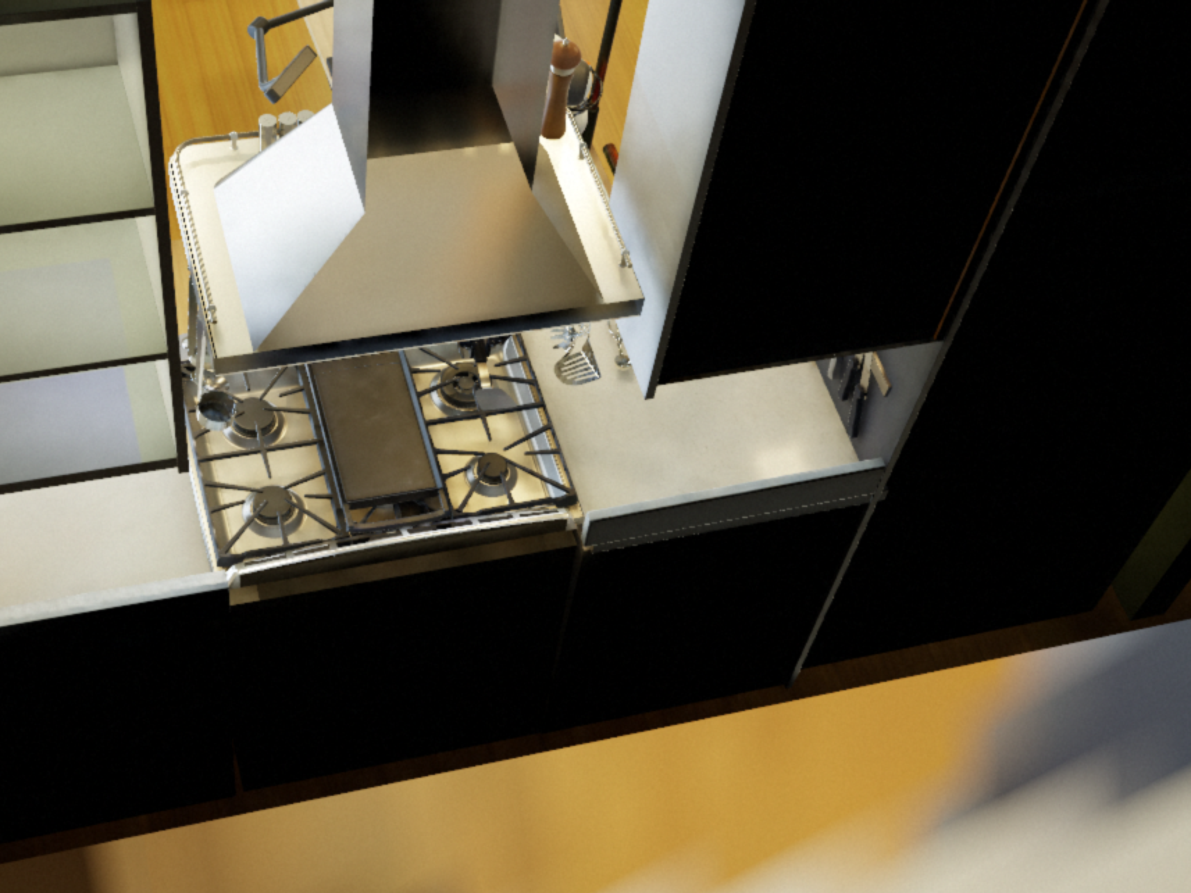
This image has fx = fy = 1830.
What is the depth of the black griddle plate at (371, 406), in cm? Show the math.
Physical size ≈ 21.8 cm
Edges: (328, 453), (426, 428)
Size in the image = sqrt((426 - 328)^2 + (453 - 428)^2) = 101 px
Depth = focal length * physical size / size in the image = 1830 * 21.8 / 101 = 395.0 cm
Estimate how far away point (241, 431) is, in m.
3.962
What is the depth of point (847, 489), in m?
4.014
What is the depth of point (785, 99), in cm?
292.1
